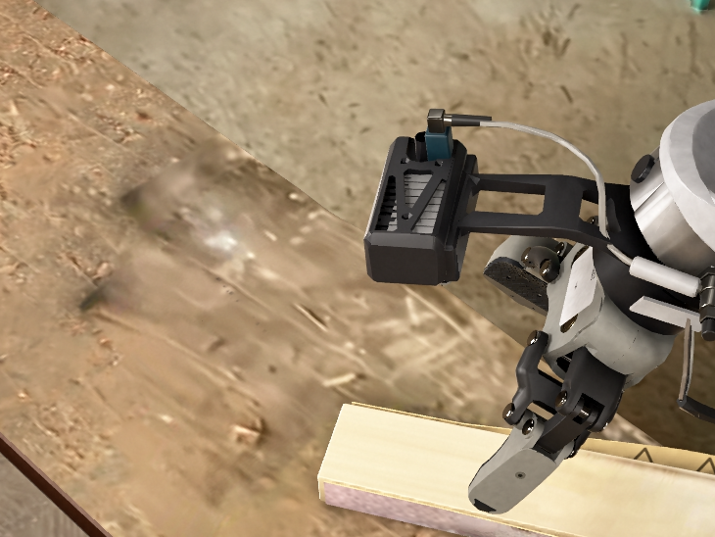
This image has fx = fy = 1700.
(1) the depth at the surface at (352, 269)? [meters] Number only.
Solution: 0.991
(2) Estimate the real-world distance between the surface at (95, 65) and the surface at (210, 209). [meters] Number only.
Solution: 0.156
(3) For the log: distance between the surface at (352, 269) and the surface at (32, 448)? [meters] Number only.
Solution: 0.210
